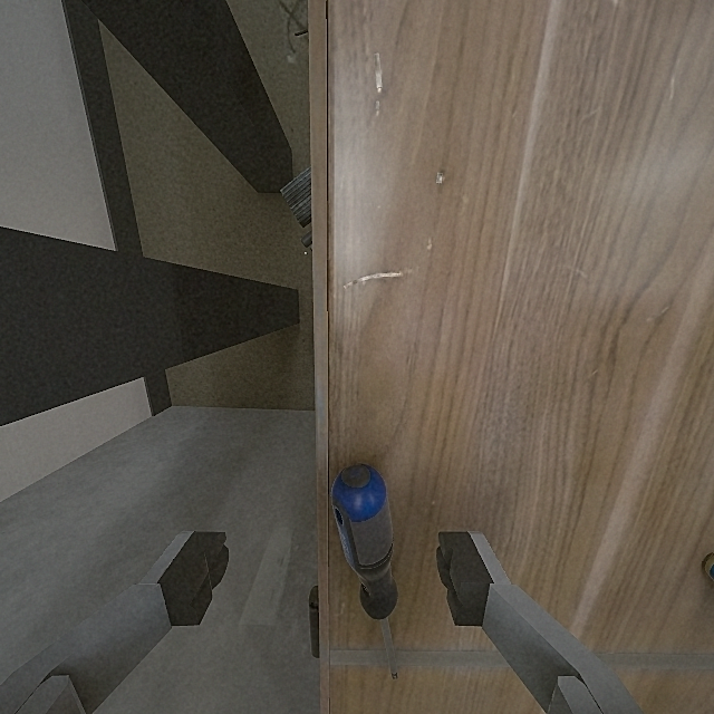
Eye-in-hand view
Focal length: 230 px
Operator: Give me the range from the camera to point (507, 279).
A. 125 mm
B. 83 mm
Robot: A
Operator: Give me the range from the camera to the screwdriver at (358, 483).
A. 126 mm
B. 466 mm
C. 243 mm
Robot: A
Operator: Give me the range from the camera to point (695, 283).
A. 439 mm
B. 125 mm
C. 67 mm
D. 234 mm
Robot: B
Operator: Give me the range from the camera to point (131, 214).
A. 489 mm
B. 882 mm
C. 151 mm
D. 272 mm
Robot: B
